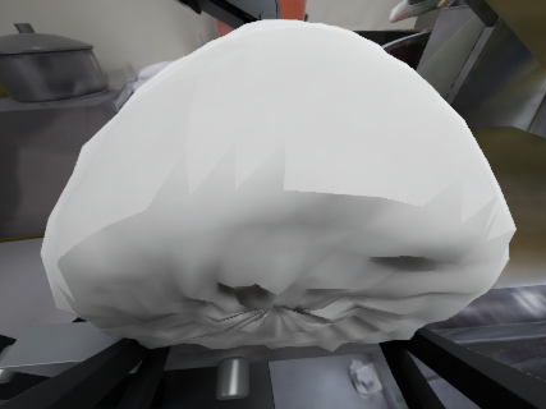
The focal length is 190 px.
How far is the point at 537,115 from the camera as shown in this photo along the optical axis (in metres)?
0.421

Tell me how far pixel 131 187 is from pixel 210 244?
0.056 ft

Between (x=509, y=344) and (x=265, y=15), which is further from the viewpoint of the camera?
(x=509, y=344)

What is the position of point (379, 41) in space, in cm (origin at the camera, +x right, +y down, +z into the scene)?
(55.7, -87.3, 105.2)

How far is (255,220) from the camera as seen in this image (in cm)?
3.2

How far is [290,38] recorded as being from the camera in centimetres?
5.4

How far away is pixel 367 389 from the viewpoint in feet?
2.001

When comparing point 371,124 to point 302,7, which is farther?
point 302,7

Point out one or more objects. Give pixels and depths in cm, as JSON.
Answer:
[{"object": "large white dough roll", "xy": [336, 212], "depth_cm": 3.2}, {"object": "grey metal pot", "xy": [35, 69], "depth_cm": 68.5}]

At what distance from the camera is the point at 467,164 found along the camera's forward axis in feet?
0.129

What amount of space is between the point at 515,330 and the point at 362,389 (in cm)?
70.8

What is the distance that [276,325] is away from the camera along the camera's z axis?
0.215ft

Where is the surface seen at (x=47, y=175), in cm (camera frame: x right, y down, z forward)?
(-111.0, -13.8, 86.8)

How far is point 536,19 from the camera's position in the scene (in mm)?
275

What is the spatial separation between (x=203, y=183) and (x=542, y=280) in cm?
26.3

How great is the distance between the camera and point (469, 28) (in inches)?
13.47

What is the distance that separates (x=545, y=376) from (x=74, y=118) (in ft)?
4.623

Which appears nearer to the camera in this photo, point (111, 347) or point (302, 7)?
point (111, 347)
